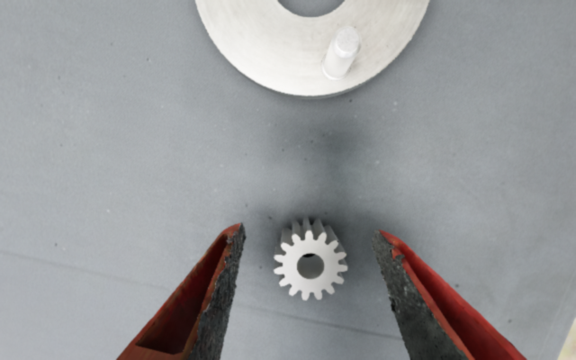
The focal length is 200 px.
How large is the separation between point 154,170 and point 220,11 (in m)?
0.11

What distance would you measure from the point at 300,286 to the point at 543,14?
0.706 feet

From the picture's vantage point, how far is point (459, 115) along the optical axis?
128mm

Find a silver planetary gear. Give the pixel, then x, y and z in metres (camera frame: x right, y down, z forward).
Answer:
[291, 273], at (0.002, 0.053, 0.115)

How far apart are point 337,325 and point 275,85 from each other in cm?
16.8

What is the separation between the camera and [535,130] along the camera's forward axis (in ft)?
0.42

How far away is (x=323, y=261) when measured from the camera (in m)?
0.11

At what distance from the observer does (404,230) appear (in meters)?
0.14

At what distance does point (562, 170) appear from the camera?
13.0 centimetres

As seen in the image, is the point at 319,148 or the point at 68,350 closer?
the point at 319,148

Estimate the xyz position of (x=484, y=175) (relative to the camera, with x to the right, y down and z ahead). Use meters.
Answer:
(0.128, -0.003, 0.131)

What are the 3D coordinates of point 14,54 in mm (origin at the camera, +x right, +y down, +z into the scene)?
(-175, -80, 130)

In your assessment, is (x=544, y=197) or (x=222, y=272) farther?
(x=544, y=197)

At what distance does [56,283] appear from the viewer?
0.483 feet

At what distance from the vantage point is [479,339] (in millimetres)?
51

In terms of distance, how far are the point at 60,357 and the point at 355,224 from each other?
243 mm

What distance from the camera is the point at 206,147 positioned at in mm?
134
